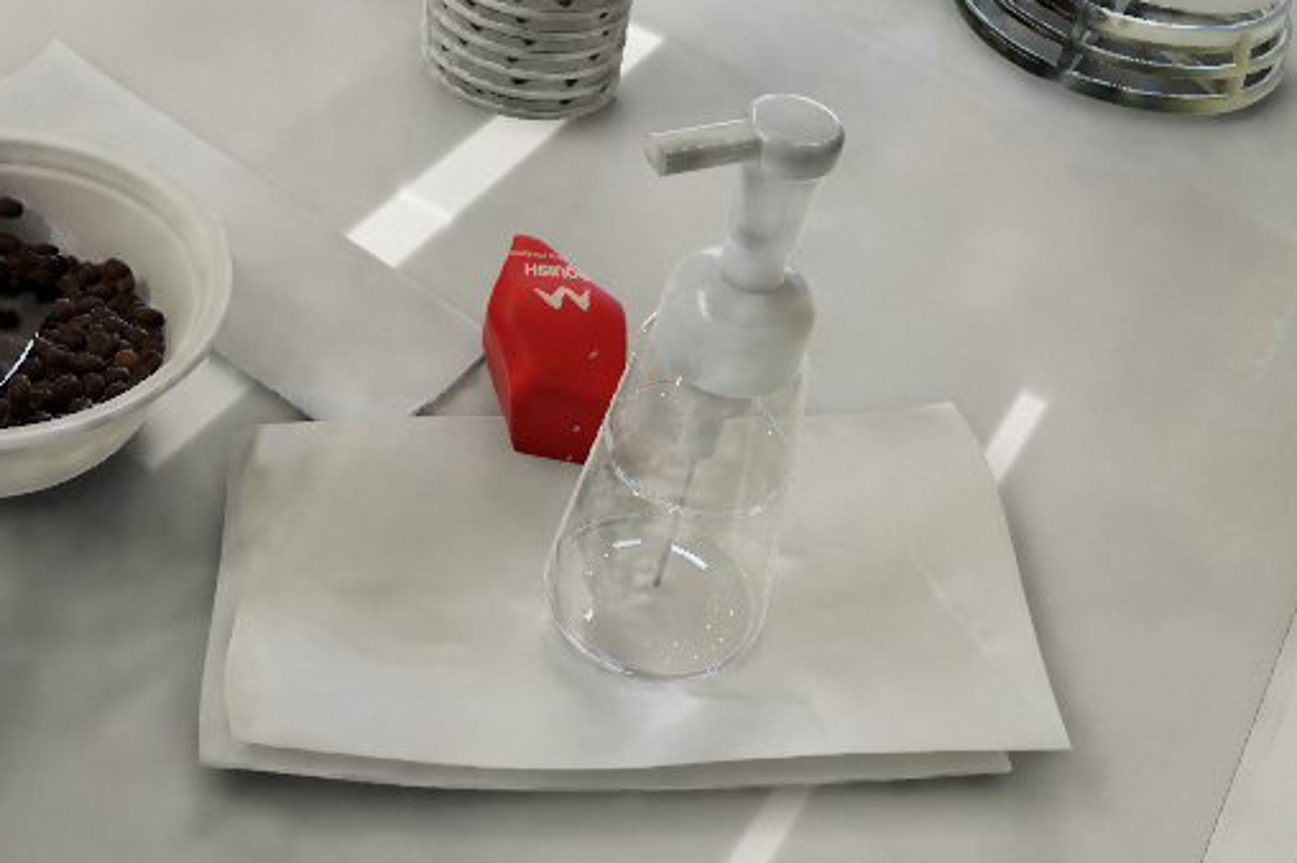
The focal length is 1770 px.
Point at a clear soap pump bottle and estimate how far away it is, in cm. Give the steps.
Location: (698, 471)
Opposite edges: (582, 467), (778, 540)
Size in pixels = sqrt((778 - 582)**2 + (540 - 467)**2) = 209 px
True size ~ 6.1 cm
Depth = focal length * true size / size in pixels = 1770 * 6.1 / 209 = 51.7 cm
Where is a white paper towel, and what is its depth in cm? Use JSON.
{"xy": [899, 570], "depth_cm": 58.1}
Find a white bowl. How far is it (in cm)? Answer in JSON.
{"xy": [167, 220], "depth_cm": 59.1}
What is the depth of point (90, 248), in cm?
61.0
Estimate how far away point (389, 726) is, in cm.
49.4
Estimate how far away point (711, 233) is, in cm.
71.2
